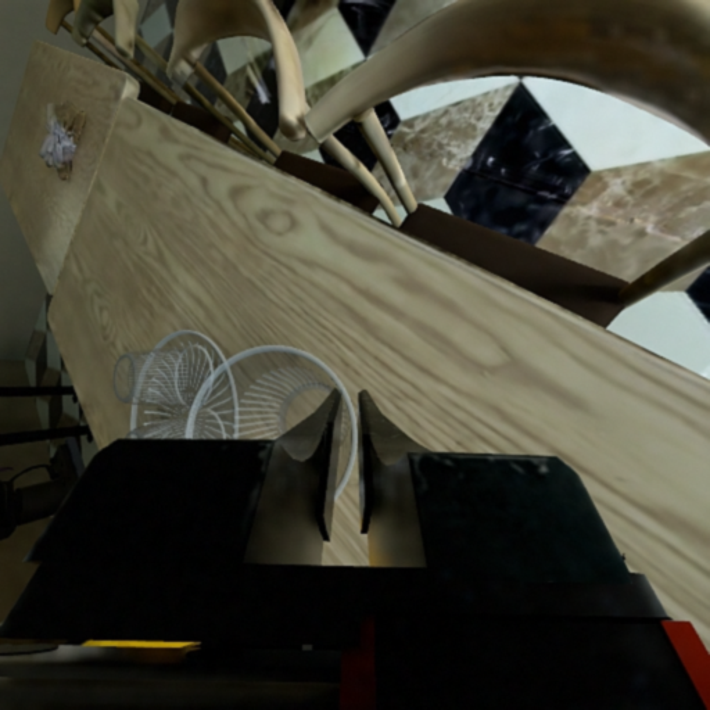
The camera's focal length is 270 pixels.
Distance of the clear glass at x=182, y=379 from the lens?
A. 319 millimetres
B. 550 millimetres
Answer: A
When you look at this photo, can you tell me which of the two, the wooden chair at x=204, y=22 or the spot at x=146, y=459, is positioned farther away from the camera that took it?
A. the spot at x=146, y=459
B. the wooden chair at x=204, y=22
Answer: B
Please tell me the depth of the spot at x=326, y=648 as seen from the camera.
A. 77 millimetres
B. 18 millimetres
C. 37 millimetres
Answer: A
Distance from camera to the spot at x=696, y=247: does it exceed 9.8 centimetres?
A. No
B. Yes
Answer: B
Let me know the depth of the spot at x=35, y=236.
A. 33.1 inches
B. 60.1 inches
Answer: A
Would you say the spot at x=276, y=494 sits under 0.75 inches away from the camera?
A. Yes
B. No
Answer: B
